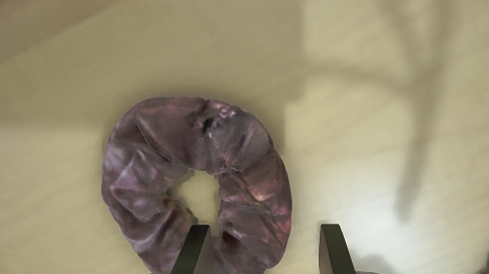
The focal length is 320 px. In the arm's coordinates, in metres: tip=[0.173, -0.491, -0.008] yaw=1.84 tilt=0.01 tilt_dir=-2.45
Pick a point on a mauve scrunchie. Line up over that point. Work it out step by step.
Mauve scrunchie: pixel (159, 225)
Spot straight below the gripper: (268, 207)
Gap right in the picture ≈ -0.056 m
Gap up in the picture ≈ -0.011 m
Picture right, in the arm's axes = (cos(yaw), sin(yaw)) = (cos(1.84), sin(1.84)) = (-0.266, 0.964)
Picture up, in the arm's axes = (-sin(yaw), cos(yaw)) = (-0.964, -0.266)
Move = gap right × picture right + gap up × picture up = -0.056 × (-0.266, 0.964) + (-0.011) × (-0.964, -0.266) = (0.026, -0.051) m
New position = tip + move = (0.173, -0.491) + (0.026, -0.051) = (0.199, -0.542) m
Distance to move = √(0.026² + (-0.051)²) = 0.057 m
Lined up to begin with (within 0.02 m)? 0.057 ≥ 0.02, so no
